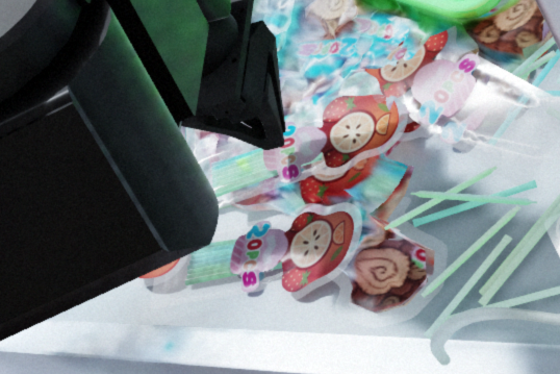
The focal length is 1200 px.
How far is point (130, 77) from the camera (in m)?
0.394
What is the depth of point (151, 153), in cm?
39.7
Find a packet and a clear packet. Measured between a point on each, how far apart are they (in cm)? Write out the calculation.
Packet: at (293, 260), depth ≈ 77.6 cm
Clear packet: at (501, 116), depth ≈ 74.2 cm
Difference across the image ≈ 15.6 cm
Depth difference = 77.6 - 74.2 = 3.4 cm
Straight-line distance = sqrt(difference across the image^2 + depth difference^2) = sqrt(15.6^2 + 3.4^2) = 16.0 cm
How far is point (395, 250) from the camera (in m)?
0.742
